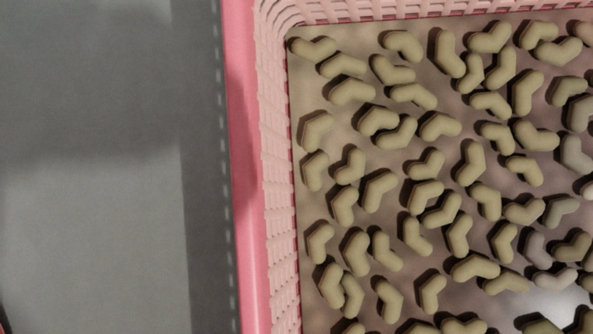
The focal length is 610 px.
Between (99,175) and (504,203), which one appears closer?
(504,203)

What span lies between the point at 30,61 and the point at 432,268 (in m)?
0.21

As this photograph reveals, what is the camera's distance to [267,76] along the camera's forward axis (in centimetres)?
22.8

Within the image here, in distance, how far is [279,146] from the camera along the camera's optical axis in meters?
0.25

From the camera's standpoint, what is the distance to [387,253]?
0.26 metres

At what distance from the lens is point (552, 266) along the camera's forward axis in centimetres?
26.1

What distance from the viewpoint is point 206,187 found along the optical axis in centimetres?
28.2

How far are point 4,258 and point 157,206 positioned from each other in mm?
78

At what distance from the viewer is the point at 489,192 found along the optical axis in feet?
0.83

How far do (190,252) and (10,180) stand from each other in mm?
92

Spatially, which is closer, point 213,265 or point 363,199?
point 363,199

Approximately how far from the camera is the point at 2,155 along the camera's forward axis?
0.28 m

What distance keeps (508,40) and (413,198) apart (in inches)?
3.10

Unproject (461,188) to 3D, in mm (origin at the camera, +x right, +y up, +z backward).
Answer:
(71, -9, -261)

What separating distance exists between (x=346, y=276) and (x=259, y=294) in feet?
0.21

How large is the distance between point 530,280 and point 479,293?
22mm

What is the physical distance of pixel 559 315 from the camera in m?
0.26

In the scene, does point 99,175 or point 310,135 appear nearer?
point 310,135

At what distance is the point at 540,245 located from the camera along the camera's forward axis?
25.4 cm

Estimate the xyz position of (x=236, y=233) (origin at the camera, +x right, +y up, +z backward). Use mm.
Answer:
(-20, -23, -205)

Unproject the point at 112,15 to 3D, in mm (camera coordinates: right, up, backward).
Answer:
(-85, 70, -281)
